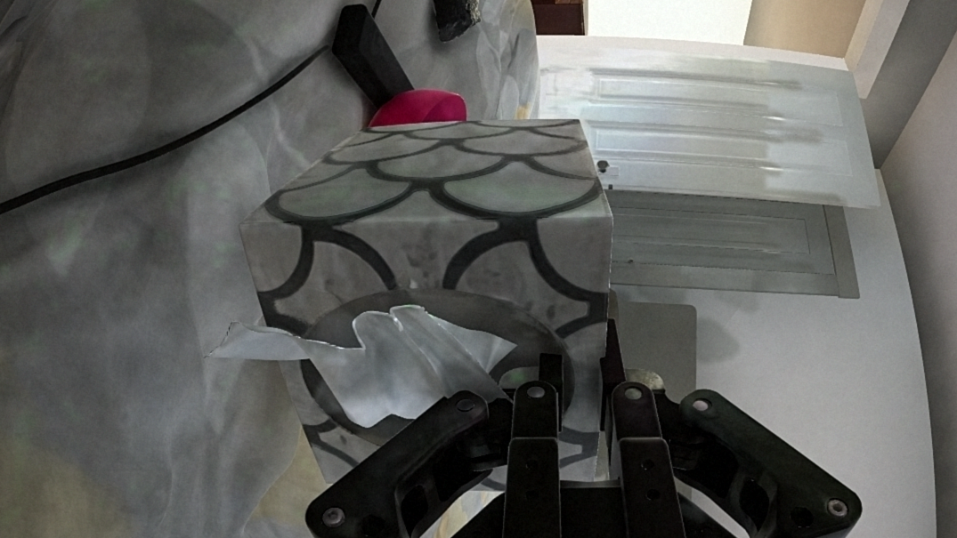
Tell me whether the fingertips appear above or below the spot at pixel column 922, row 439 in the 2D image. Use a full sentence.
In the 2D image, the fingertips are above the spot at pixel column 922, row 439.
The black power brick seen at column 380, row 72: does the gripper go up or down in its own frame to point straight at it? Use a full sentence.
In the gripper's own frame, pointing straight at the black power brick seen at column 380, row 72 requires the gripper to move up.
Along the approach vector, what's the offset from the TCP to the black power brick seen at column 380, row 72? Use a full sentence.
Along where the gripper points, the separation between its tips and the black power brick seen at column 380, row 72 is 26.8 centimetres.
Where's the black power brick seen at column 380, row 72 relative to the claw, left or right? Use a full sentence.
The lateral correction needed for the black power brick seen at column 380, row 72 is to the left.
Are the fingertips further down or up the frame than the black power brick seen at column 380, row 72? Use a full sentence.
The fingertips are further down in the frame.
